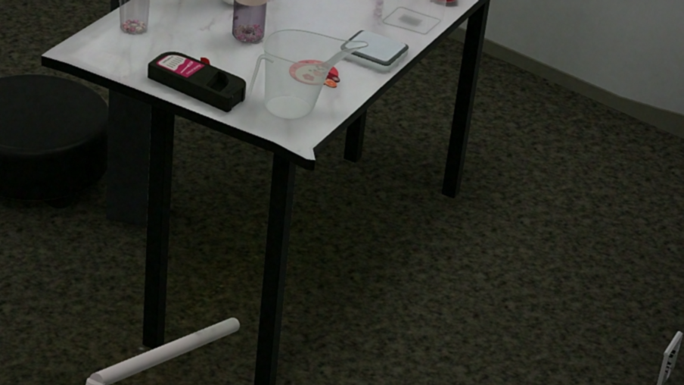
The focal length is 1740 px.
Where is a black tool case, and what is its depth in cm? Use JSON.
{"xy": [183, 69], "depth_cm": 394.4}
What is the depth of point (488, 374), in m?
4.472
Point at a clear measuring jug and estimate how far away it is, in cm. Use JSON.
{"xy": [306, 70], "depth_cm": 379.6}
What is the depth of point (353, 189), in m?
5.139
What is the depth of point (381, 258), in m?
4.857
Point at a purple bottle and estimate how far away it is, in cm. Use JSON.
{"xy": [244, 20], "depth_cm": 411.0}
